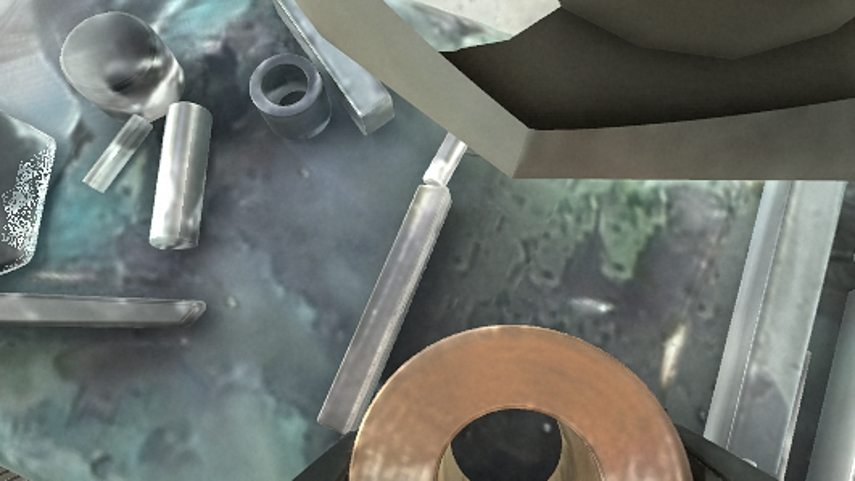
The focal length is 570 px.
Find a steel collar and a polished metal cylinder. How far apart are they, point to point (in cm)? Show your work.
Steel collar: pixel (266, 100), depth ≈ 15.3 cm
Polished metal cylinder: pixel (181, 234), depth ≈ 14.9 cm
Offset across the image ≈ 4.2 cm
Depth offset = 15.3 - 14.9 = 0.4 cm
Distance = √(offset across the image² + depth offset²) = √(4.2² + 0.4²) = 4.2 cm
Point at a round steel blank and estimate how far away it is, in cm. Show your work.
Pixel: (116, 53)
Edge pixels: (90, 100), (156, 33)
Apparent span = √((156 - 90)² + (100 - 33)²) = 94 px
Actual span ≈ 2.5 cm
Distance = focal length · actual span / apparent span = 570 · 2.5 / 94 = 15.2 cm
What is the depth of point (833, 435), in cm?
13.6
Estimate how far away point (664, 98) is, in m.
0.024
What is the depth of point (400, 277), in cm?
14.1
